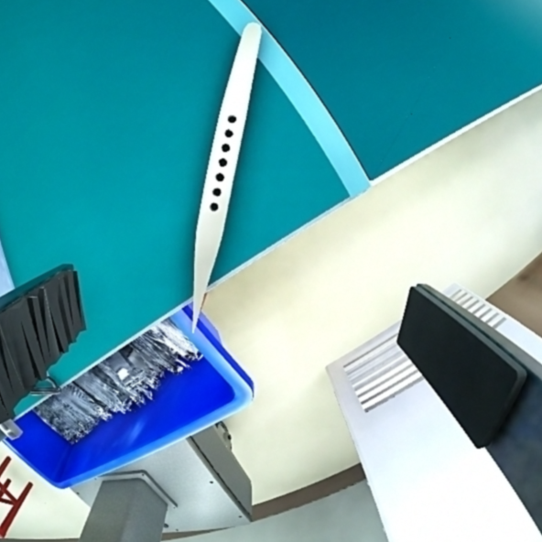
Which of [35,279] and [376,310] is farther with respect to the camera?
[376,310]

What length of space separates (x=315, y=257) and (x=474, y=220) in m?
0.605

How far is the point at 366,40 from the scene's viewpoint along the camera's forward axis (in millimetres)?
103

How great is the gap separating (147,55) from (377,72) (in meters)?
0.093

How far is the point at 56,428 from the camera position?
39.9 cm

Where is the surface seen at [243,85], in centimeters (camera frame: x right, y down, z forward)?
(-0.9, -6.9, 10.2)

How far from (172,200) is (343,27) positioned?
103mm

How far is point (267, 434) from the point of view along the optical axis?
1125 mm

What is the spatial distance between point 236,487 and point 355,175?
0.915 metres

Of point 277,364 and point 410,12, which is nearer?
point 410,12

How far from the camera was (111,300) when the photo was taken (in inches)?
4.97

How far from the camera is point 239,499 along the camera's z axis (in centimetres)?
72.0

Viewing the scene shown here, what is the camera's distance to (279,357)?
102.3 centimetres

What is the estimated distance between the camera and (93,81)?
99mm

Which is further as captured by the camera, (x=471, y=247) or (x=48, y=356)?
(x=471, y=247)

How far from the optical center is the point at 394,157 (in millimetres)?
118

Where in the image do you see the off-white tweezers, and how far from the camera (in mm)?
(236,107), 104 mm

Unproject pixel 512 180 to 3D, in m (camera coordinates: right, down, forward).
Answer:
(0.911, -0.351, 0.902)
